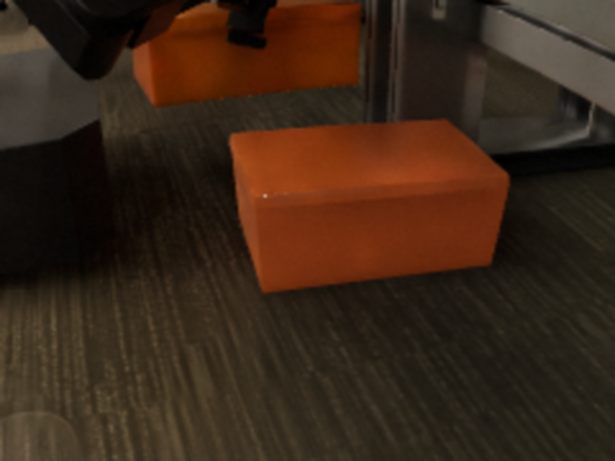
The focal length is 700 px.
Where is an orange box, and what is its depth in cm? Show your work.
Position in the image: (418, 234)
Edges: (241, 224), (494, 250)
Apparent span = √((494 − 241)² + (250 − 224)²) = 254 px
Actual span ≈ 41.9 cm
Distance = focal length × actual span ÷ apparent span = 700 × 41.9 ÷ 254 = 115.5 cm
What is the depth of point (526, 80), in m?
2.08
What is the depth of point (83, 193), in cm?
103.2
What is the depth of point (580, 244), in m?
1.24
